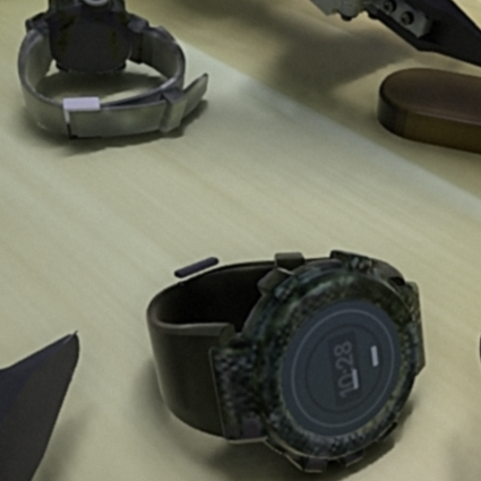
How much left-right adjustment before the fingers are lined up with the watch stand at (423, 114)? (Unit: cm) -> right by 6.0 centimeters
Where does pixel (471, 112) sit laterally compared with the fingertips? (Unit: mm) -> right by 80 millimeters
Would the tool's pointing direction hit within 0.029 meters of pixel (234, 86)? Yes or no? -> no
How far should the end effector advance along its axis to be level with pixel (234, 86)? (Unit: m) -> 0.179 meters
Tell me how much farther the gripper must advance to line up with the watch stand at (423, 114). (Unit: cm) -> 13.1 centimeters
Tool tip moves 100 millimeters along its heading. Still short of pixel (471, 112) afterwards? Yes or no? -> yes
